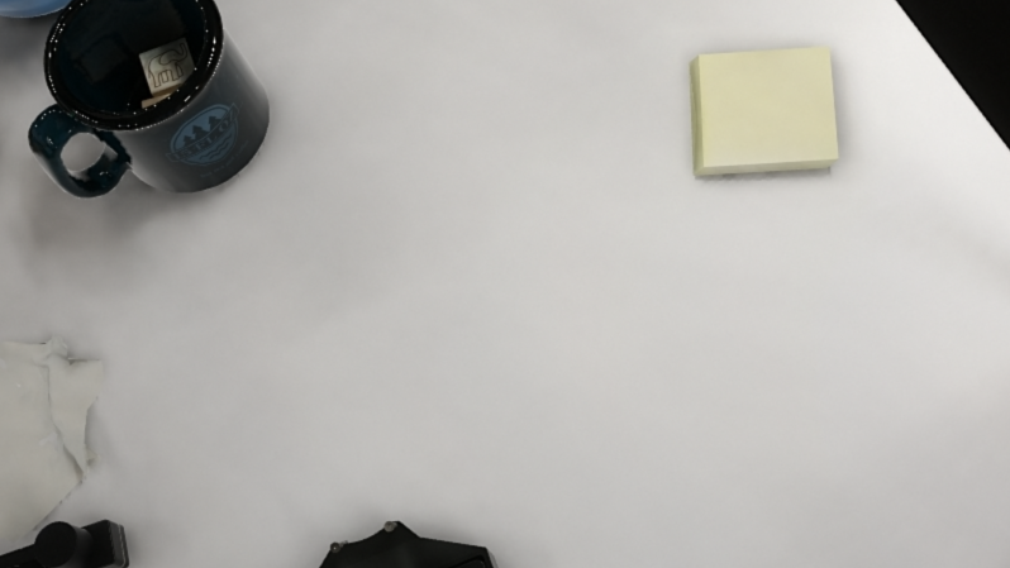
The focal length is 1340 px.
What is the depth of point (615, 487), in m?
0.717
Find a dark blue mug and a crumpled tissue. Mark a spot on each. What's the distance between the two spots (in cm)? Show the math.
Dark blue mug: pixel (105, 29), depth ≈ 78.3 cm
Crumpled tissue: pixel (6, 438), depth ≈ 76.1 cm
Difference in the image plane ≈ 24.1 cm
Depth difference = 78.3 - 76.1 = 2.2 cm
Straight-line distance = √(difference in the image plane² + depth difference²) = √(24.1² + 2.2²) = 24.2 cm
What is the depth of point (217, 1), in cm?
86.5
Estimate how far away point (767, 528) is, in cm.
70.0
